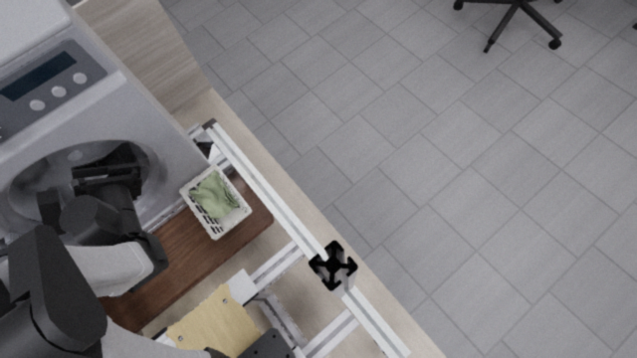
Question: How far away does the green cloth at [213, 191] sit from the point where this was shot?
A) 0.5 meters B) 0.7 meters C) 0.3 meters D) 1.1 meters
Answer: B

Question: Please tell me the depth of the white basket at [229, 222] as seen from the camera.
A) 0.7 meters B) 0.5 meters
Answer: A

Question: Guess how far the surface at [330, 127] is from the lens.
A) 1.8 meters B) 3.6 meters
Answer: A

Question: What's the 3D distance the surface at [330, 127] to the green cloth at [213, 191]?
A) 2.4 meters B) 1.6 meters C) 1.1 meters D) 3.5 meters
Answer: C

Question: How far does the surface at [454, 46] lie from the point of view of this shot?
A) 3.1 meters B) 1.9 meters
Answer: B

Question: Tell me the distance from the viewpoint to the surface at [399, 227].
A) 0.8 meters B) 1.6 meters
Answer: B

Question: Measured from the camera, is the surface at [59, 60] farther than the surface at [476, 112]?
A) No B) Yes
Answer: A

